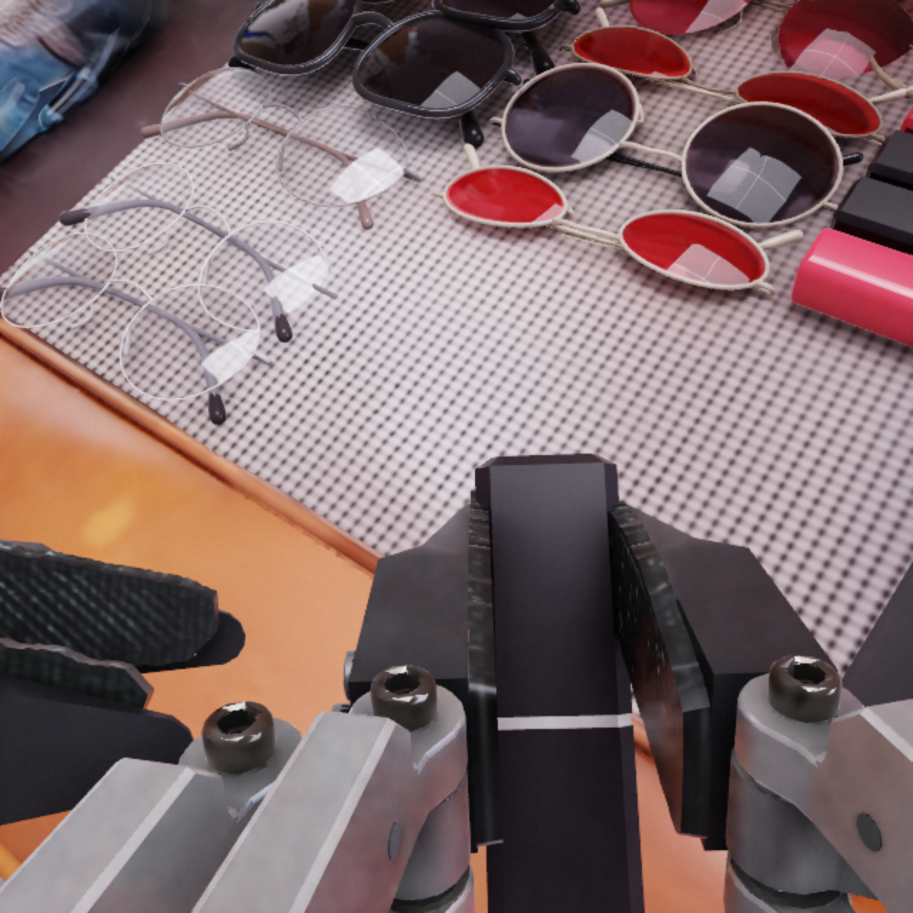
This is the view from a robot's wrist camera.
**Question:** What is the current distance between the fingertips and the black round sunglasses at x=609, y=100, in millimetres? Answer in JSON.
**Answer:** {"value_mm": 238}

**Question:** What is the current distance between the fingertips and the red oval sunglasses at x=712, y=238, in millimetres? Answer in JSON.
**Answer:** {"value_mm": 183}

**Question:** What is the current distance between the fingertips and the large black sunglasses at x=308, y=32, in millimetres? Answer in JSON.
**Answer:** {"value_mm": 305}

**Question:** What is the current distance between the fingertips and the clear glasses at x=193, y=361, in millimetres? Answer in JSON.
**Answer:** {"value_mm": 199}

